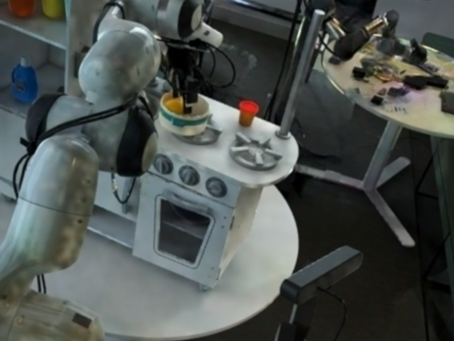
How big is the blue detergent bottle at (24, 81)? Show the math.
Actual span ≈ 9.8 cm
Edges: (24, 67), (24, 102)
Span in pixels = 102 − 67 = 35 px
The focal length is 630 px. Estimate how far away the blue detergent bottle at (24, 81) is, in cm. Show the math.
Depth = focal length × actual span ÷ span in pixels = 630 × 9.8 ÷ 35 = 176.4 cm
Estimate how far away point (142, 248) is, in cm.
176.8
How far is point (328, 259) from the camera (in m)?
0.952
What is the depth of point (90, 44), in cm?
159.6
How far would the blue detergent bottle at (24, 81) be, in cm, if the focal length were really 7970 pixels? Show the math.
Depth = focal length × actual span ÷ span in pixels = 7970 × 9.8 ÷ 35 = 2231.6 cm
